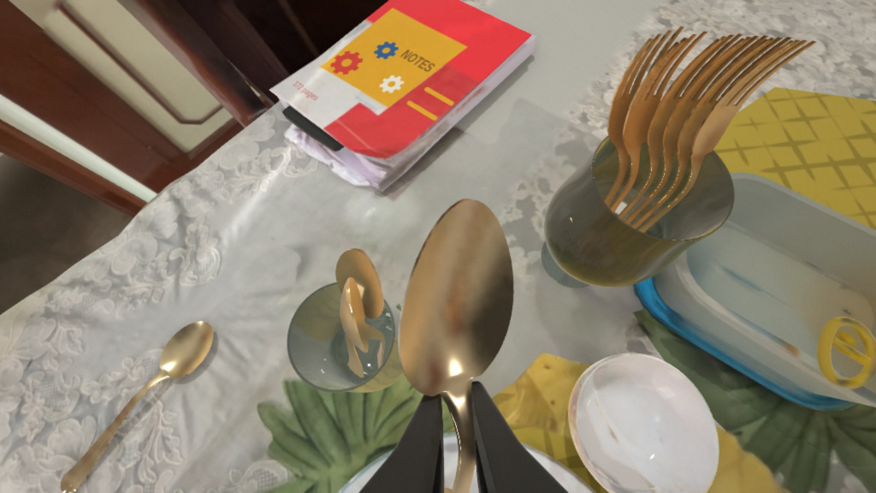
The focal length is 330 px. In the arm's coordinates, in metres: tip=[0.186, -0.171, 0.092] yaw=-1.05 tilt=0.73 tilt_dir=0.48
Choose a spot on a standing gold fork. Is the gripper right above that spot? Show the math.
Standing gold fork: pixel (725, 116)
Spot straight below the gripper: (448, 381)
Offset right in the image ≈ 0.154 m
Offset up in the image ≈ 0.130 m
Image right, in the arm's axes = (cos(yaw), sin(yaw)) = (cos(-1.05), sin(-1.05)) = (0.498, -0.867)
Image up, in the arm's axes = (-sin(yaw), cos(yaw)) = (0.867, 0.498)
Move = offset right * image right + offset up * image up = 0.154 * (0.498, -0.867) + 0.130 * (0.867, 0.498) = (0.189, -0.069) m
New position = tip + move = (0.186, -0.171) + (0.189, -0.069) = (0.375, -0.240) m
Distance to move = sqrt(0.189^2 + (-0.069)^2) = 0.201 m
Lined up (within 0.02 m)? 0.201 >= 0.02, so no
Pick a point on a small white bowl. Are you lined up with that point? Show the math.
Small white bowl: pixel (636, 395)
Spot straight below the gripper: (448, 381)
Offset right in the image ≈ 0.153 m
Offset up in the image ≈ -0.017 m
Image right, in the arm's axes = (cos(yaw), sin(yaw)) = (cos(-1.05), sin(-1.05)) = (0.498, -0.867)
Image up, in the arm's axes = (-sin(yaw), cos(yaw)) = (0.867, 0.498)
Move = offset right * image right + offset up * image up = 0.153 * (0.498, -0.867) + (-0.017) * (0.867, 0.498) = (0.061, -0.141) m
New position = tip + move = (0.186, -0.171) + (0.061, -0.141) = (0.247, -0.312) m
Distance to move = sqrt(0.061^2 + (-0.141)^2) = 0.154 m
Lined up (within 0.02 m)? 0.154 >= 0.02, so no
